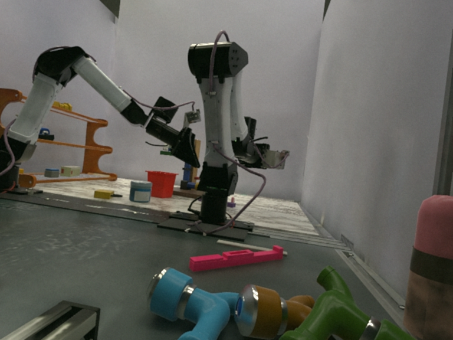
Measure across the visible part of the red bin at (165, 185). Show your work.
Actual size ≈ 9.6 cm
Edges: (160, 198), (161, 171)
Apparent size = √((161 − 160)² + (198 − 171)²) = 27 px
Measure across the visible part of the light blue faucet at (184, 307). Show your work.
Actual size ≈ 7.1 cm
Edges: (146, 293), (227, 323)
Apparent size = √((227 − 146)² + (323 − 293)²) = 86 px
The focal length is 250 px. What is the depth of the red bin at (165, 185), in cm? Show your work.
Depth = focal length × actual size ÷ apparent size = 250 × 9.6 ÷ 27 = 88.9 cm
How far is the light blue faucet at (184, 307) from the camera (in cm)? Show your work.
Depth = focal length × actual size ÷ apparent size = 250 × 7.1 ÷ 86 = 20.6 cm
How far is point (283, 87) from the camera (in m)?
1.347
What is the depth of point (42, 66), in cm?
69.2
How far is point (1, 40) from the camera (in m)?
0.911
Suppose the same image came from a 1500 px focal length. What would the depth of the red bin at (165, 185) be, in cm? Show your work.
Depth = focal length × actual size ÷ apparent size = 1500 × 9.6 ÷ 27 = 533.3 cm
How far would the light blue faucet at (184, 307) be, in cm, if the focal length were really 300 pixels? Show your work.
Depth = focal length × actual size ÷ apparent size = 300 × 7.1 ÷ 86 = 24.8 cm
